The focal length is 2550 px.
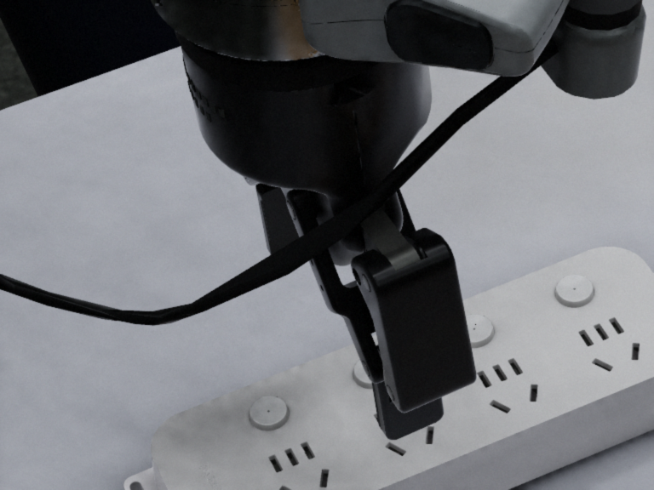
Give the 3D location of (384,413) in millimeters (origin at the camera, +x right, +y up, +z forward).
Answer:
(19, -56, 849)

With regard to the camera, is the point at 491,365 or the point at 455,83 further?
the point at 455,83

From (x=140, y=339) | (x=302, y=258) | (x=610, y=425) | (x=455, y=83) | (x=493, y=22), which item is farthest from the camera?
(x=455, y=83)

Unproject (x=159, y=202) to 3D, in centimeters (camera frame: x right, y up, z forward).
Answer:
(-7.0, 1.8, 106.4)

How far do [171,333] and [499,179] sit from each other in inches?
5.91

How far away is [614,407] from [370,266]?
191mm

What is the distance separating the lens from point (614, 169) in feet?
3.43

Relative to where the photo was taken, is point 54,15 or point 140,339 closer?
point 140,339

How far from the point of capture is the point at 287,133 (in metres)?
0.77

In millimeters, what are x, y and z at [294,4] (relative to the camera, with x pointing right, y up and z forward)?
(-9, 68, 718)

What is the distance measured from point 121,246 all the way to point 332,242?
0.28 m

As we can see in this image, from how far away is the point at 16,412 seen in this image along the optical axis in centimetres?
100.1

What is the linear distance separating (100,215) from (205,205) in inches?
1.75

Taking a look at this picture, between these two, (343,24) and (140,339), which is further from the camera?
(140,339)

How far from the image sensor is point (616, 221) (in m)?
1.03

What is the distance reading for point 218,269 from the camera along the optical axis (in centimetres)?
103.6

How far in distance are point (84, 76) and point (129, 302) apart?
0.44 metres

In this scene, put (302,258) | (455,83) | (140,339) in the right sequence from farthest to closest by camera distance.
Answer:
(455,83) → (140,339) → (302,258)

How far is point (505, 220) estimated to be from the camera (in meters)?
1.03

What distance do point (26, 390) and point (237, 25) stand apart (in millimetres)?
319

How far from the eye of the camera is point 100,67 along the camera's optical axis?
1447mm

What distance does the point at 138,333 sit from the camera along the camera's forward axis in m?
1.02

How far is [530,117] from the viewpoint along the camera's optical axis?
107.0 cm
